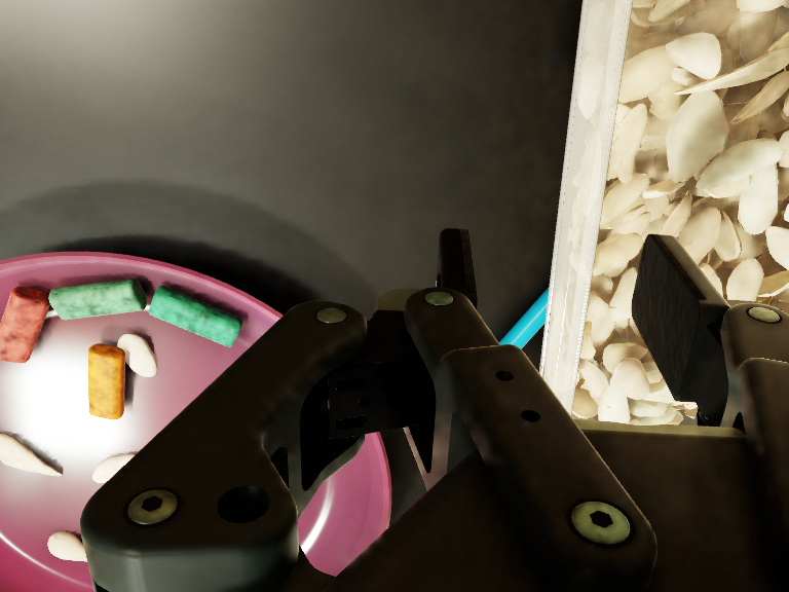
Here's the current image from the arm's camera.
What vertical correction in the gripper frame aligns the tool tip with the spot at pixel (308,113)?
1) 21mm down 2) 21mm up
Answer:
2) 21mm up
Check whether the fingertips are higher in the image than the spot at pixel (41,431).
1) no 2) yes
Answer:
2) yes
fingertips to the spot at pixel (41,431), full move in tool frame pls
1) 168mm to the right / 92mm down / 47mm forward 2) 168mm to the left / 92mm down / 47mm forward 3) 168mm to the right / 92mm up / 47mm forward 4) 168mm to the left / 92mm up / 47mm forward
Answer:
2) 168mm to the left / 92mm down / 47mm forward
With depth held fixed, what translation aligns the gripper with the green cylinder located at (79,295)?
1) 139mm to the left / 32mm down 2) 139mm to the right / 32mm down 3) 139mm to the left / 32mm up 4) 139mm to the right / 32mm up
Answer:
1) 139mm to the left / 32mm down
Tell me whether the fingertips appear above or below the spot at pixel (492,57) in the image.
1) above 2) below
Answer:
2) below
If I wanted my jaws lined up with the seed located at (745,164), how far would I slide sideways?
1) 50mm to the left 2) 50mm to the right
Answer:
2) 50mm to the right
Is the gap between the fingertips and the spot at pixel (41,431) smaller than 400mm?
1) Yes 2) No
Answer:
1) Yes
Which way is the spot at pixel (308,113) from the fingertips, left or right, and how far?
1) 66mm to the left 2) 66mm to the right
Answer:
1) 66mm to the left
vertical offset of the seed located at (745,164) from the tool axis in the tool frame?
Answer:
19mm up
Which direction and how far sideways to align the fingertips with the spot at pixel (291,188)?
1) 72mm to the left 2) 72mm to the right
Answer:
1) 72mm to the left
